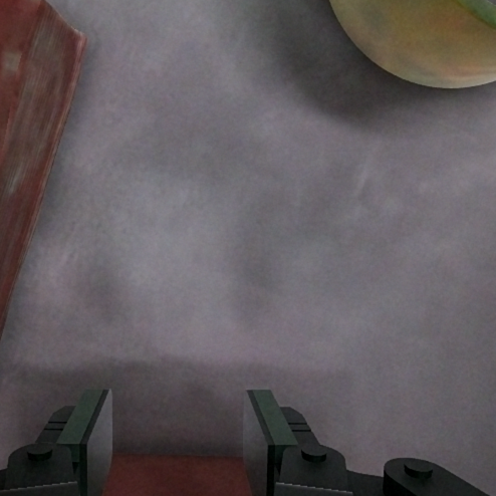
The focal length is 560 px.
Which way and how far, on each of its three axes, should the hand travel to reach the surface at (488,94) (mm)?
Right 102 mm / up 96 mm / forward 45 mm
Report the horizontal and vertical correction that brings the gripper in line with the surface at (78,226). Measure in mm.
Left 34 mm / up 52 mm
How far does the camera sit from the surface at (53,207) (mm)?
Around 188 mm
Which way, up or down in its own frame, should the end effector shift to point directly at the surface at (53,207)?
Up
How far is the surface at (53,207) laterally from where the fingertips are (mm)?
Left 42 mm
